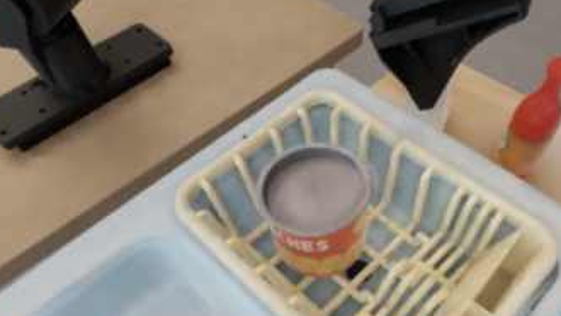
Quick check: how far is the surface at (403, 131) from the surface at (247, 189)? Round it. Tell me briefly. The distance from the surface at (403, 131) to the surface at (247, 189) is 0.11 metres.
Say the depth of the surface at (493, 197). Round it. Tell me briefly. The camera sees the surface at (493, 197) at a depth of 0.23 metres.
Guess how far the surface at (172, 138) is from the lens. Round it. Tell me briefly. Relative to the camera, the surface at (172, 138) sits at a depth of 0.47 metres.
What's the depth of the surface at (26, 148) in this frame? Round it. Tell me briefly. The camera is separated from the surface at (26, 148) by 0.48 metres.
